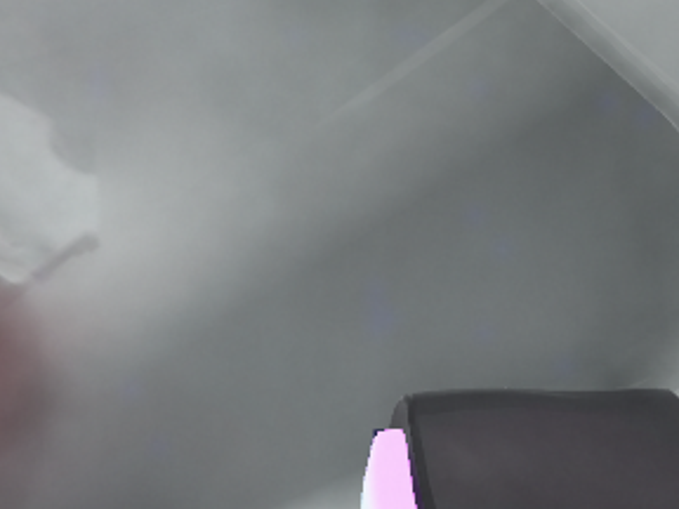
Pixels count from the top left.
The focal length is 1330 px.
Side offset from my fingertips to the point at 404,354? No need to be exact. 0.03 metres to the right
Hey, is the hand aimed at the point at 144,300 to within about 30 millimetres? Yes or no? no
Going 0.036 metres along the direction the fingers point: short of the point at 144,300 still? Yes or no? yes
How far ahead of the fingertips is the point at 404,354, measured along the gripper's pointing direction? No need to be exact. 0.03 metres
